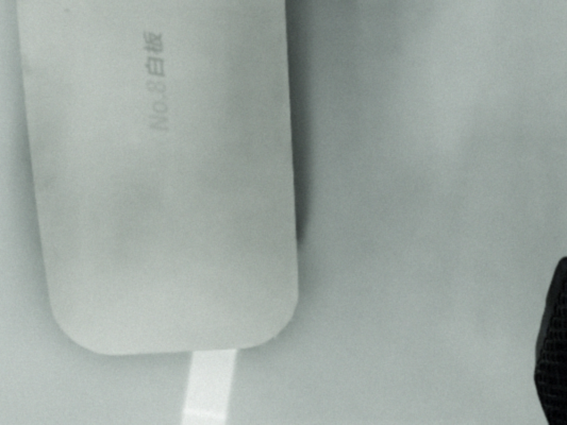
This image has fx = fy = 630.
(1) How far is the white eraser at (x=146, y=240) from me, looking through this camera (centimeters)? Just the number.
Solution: 14.6
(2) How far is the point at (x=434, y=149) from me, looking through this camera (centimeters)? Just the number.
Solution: 17.4
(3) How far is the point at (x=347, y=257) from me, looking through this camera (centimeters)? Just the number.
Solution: 17.7
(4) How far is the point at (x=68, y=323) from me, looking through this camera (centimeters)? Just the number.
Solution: 15.2
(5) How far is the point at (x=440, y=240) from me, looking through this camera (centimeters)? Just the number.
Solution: 17.7
